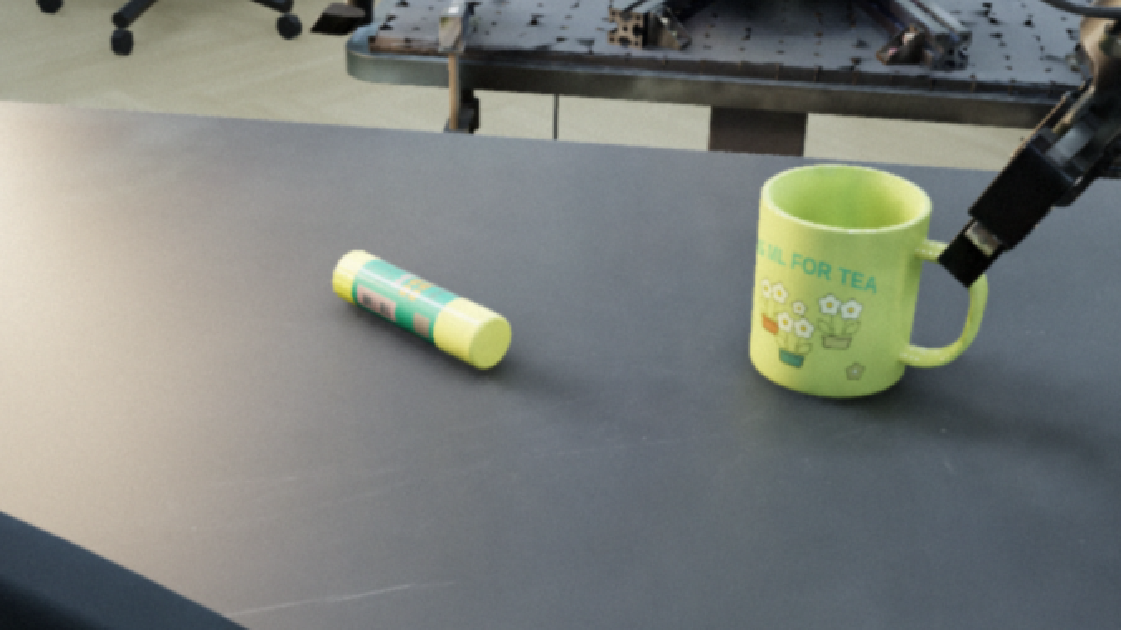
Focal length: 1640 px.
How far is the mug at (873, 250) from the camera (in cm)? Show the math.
True size ≈ 12.1 cm
Endpoints: (863, 396), (879, 170)
Size in pixels = sqrt((879 - 863)^2 + (396 - 170)^2) = 227 px
Distance = focal length * true size / size in pixels = 1640 * 12.1 / 227 = 87.4 cm
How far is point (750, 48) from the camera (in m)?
1.328
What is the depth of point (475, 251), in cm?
100.0
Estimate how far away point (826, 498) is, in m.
0.772
